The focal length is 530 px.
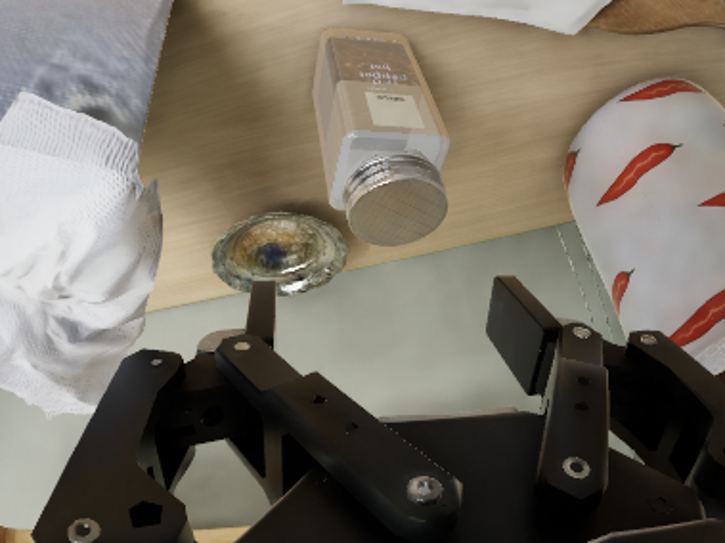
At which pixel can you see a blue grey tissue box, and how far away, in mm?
(43, 79), 130 mm

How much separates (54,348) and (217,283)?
240mm

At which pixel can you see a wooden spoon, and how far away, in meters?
(680, 4), 0.236 meters

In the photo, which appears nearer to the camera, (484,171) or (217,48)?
(217,48)

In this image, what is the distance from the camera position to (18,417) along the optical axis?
395mm

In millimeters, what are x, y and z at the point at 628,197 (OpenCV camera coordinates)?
(151, -40, 272)

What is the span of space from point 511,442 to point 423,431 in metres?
0.017

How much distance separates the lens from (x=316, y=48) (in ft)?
0.816

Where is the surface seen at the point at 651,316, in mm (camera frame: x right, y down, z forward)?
(154, 23, 252)

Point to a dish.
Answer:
(303, 255)

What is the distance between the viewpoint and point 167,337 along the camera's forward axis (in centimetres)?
41.5

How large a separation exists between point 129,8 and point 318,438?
0.176 metres

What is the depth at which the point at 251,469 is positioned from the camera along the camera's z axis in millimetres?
110

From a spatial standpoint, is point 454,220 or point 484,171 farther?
point 454,220

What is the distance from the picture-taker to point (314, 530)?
2.80 inches

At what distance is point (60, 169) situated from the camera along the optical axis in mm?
118

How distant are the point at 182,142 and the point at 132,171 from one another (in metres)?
0.169

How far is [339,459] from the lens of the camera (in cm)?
7.8

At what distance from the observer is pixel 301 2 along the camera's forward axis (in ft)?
0.742

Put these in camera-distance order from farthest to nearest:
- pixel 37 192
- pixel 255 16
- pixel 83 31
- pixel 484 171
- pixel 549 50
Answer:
pixel 484 171
pixel 549 50
pixel 255 16
pixel 83 31
pixel 37 192
